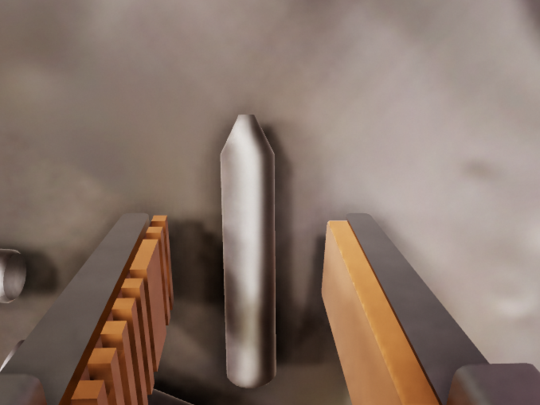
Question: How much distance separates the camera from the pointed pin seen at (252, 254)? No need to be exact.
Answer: ~0.07 m

